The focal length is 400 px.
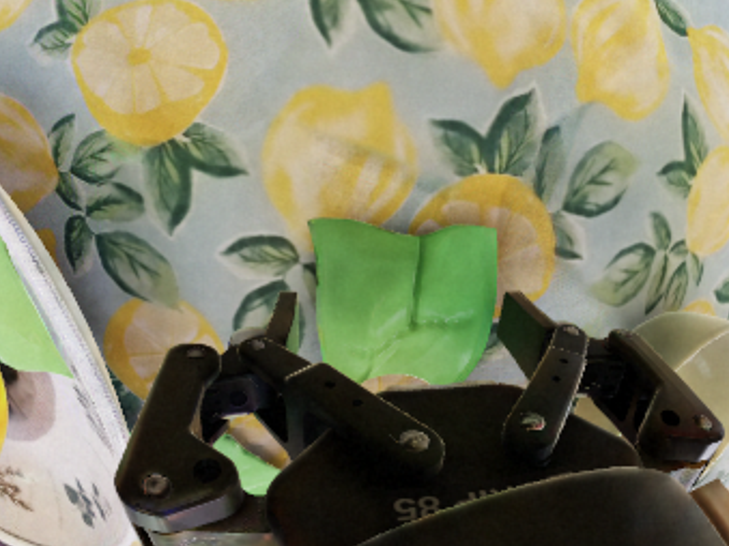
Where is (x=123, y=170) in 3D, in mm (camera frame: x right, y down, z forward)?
(-114, -48, 164)

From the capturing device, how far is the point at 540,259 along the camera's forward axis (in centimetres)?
19.6

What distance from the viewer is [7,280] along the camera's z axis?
140 mm

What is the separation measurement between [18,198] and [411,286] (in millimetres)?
215

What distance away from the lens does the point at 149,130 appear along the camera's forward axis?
0.155m

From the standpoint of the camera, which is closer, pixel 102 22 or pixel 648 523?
pixel 648 523

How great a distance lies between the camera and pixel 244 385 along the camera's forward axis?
10.8cm

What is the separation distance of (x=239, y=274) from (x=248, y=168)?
5.1cm

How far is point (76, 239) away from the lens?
0.174 m

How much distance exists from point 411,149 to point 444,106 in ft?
0.081

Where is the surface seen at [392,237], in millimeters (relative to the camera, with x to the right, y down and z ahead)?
(12, -15, 176)

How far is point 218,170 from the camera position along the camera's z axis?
16.6cm

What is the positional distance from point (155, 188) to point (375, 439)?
154mm

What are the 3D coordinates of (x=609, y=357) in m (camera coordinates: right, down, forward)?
(0.081, 0.028, 0.115)

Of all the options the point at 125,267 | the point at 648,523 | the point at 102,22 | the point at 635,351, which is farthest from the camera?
the point at 125,267

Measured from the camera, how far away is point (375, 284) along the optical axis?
6.72 inches

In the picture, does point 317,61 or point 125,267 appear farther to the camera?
point 125,267

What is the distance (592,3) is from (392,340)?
19.7cm

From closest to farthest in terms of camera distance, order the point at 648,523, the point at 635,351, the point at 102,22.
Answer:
the point at 648,523 < the point at 635,351 < the point at 102,22

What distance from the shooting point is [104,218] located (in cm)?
17.2

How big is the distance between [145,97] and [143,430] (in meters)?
0.146

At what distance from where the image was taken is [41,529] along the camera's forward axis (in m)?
0.194

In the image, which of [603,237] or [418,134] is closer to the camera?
[418,134]
